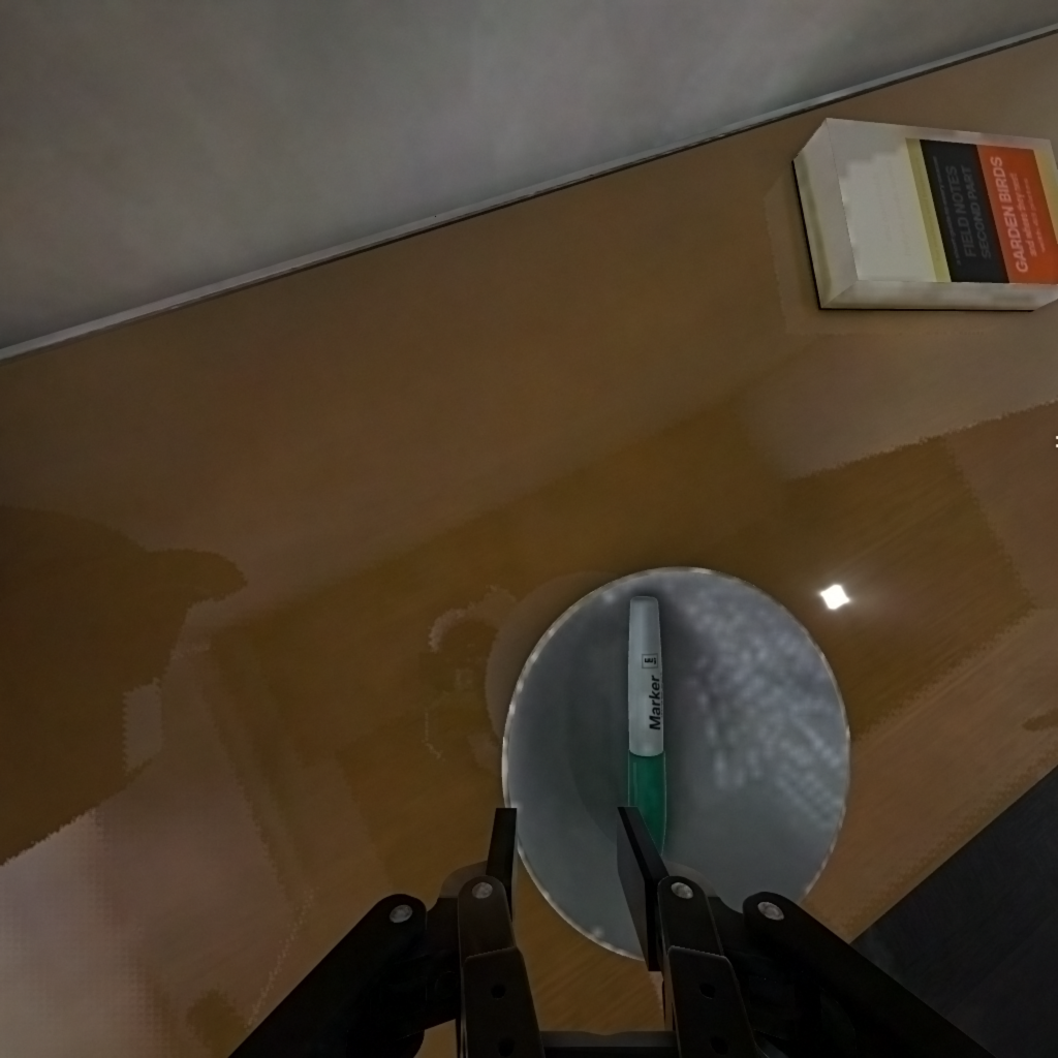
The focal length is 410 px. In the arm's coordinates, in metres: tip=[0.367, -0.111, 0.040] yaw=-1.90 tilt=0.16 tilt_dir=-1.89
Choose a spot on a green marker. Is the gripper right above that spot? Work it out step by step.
Green marker: pixel (652, 716)
Going straight down, the gripper lands at: (529, 742)
Gap right in the picture ≈ 0.067 m
Gap up in the picture ≈ 0.015 m
Picture right, in the arm's axes = (cos(yaw), sin(yaw)) = (cos(-1.90), sin(-1.90)) = (-0.323, -0.946)
Picture up, in the arm's axes = (-sin(yaw), cos(yaw)) = (0.946, -0.323)
Move = gap right × picture right + gap up × picture up = 0.067 × (-0.323, -0.946) + 0.015 × (0.946, -0.323) = (-0.007, -0.068) m
New position = tip + move = (0.367, -0.111) + (-0.007, -0.068) = (0.360, -0.179) m
Length of the move = √((-0.007)² + (-0.068)²) = 0.068 m
Lined up (within 0.02 m)? 0.068 ≥ 0.02, so no
